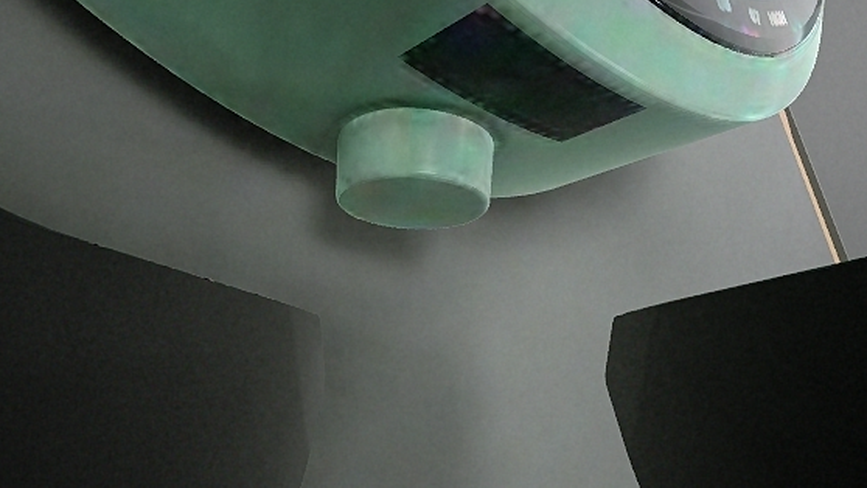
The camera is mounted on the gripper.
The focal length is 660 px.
Report the horizontal and vertical correction that brings the gripper in line with the spot at x=16, y=111. Answer in centimetres. Roughly is fine. Spell it out.
=> seven centimetres to the left, three centimetres up
How far should you strafe to line up with the spot at x=229, y=52? Answer in centimetres. Roughly is fine. Spell it out.
=> three centimetres to the left
Would moving the gripper 5 centimetres in its pointing direction leave it still before the spot at x=16, y=111?
=> no
Distance the end effector must still advance to draw even with the spot at x=229, y=52? Answer in centimetres. Roughly is fine. Spell it out.
=> two centimetres
